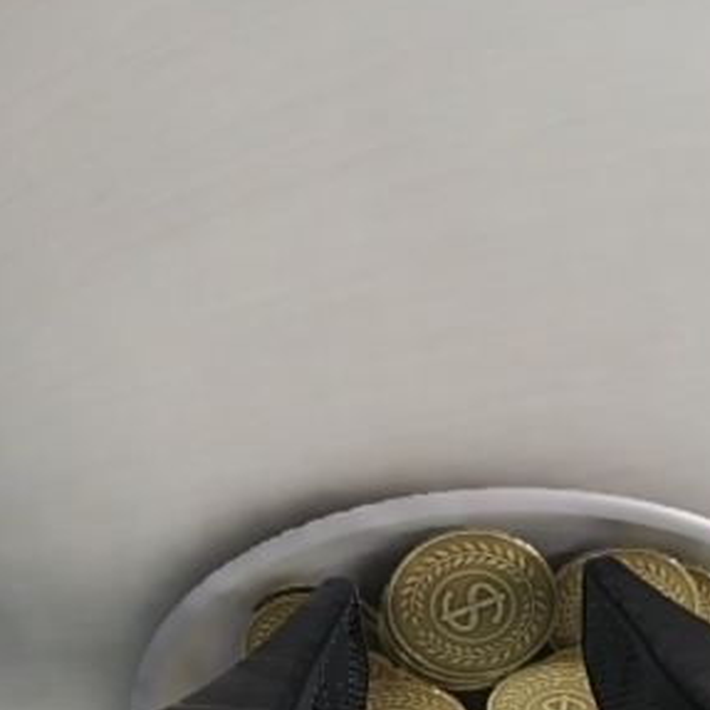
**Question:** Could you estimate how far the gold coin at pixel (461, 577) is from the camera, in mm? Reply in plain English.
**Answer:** Maybe 117 millimetres.

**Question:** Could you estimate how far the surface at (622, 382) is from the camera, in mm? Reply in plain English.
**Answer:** Maybe 114 millimetres.

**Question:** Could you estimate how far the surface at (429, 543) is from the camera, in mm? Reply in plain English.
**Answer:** Maybe 116 millimetres.

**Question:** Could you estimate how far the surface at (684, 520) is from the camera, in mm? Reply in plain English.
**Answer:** Maybe 99 millimetres.

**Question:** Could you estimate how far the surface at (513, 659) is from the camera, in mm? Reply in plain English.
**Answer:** Maybe 118 millimetres.

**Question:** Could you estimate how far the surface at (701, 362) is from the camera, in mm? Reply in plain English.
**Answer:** Maybe 110 millimetres.

